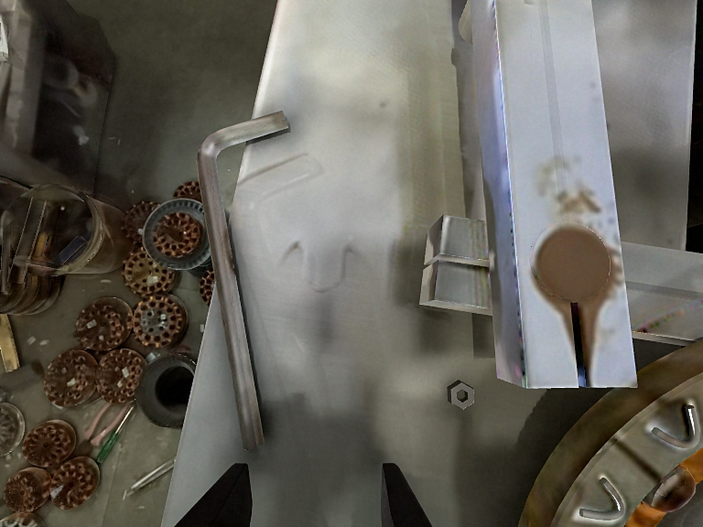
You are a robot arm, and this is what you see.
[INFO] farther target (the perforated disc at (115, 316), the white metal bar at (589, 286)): perforated disc
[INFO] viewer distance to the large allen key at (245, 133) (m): 0.15
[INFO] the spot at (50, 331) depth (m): 0.94
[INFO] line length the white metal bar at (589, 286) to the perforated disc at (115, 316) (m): 1.05
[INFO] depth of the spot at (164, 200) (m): 0.99
